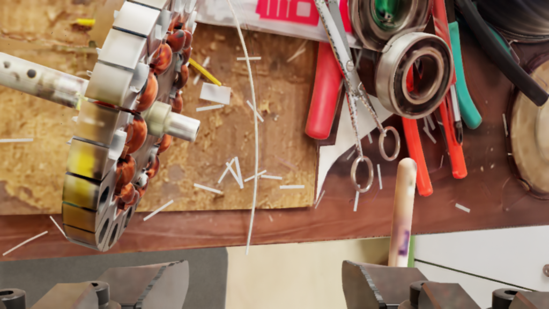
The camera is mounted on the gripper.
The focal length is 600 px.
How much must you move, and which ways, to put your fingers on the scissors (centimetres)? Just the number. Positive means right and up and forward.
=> [4.4, 9.3, 23.7]
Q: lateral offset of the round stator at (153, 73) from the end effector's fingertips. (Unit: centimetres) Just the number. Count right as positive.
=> -4.7
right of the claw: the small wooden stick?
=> yes
